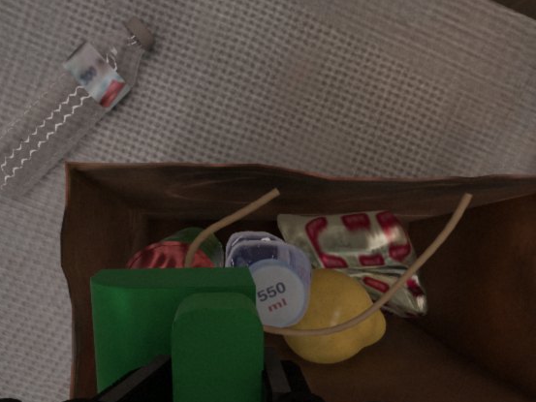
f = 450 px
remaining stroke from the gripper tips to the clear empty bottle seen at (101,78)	29 cm.
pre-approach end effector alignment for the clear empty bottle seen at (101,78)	Left: 11 cm, up: 16 cm.
